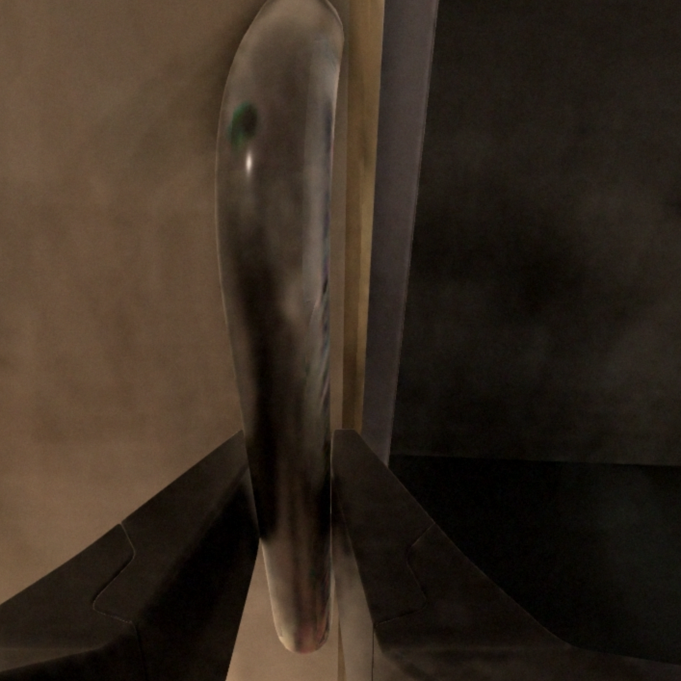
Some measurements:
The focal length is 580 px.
real distance the spot at (671, 63) to the spot at (237, 415): 17.2 inches.
the spot at (416, 27) depth from viewpoint: 3.8 inches.
real distance the spot at (49, 378) to the spot at (476, 265): 17.8 inches.
the spot at (42, 616) distance from lens: 2.1 inches.
